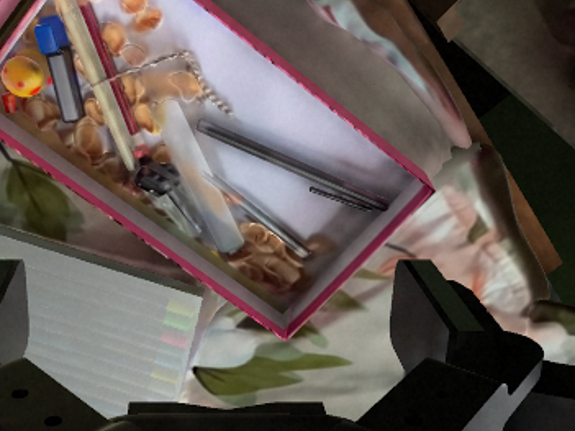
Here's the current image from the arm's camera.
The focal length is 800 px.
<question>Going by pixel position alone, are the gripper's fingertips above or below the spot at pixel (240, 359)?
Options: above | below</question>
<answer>above</answer>
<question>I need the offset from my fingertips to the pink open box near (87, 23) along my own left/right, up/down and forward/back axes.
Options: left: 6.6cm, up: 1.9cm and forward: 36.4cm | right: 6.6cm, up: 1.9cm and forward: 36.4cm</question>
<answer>left: 6.6cm, up: 1.9cm and forward: 36.4cm</answer>
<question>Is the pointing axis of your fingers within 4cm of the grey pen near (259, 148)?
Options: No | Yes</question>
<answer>No</answer>
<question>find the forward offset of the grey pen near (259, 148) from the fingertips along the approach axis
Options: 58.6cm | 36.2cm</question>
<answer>36.2cm</answer>
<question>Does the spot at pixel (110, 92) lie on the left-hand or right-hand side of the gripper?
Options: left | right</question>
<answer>left</answer>
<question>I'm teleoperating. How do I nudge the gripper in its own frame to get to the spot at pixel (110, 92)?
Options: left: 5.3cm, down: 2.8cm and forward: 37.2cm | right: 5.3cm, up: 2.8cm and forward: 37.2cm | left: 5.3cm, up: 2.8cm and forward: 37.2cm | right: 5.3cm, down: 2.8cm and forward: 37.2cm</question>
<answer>left: 5.3cm, down: 2.8cm and forward: 37.2cm</answer>
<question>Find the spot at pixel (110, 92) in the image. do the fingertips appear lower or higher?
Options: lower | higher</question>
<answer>lower</answer>
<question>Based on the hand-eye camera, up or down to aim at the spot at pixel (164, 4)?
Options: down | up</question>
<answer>up</answer>
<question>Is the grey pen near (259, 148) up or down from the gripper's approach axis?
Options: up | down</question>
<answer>down</answer>
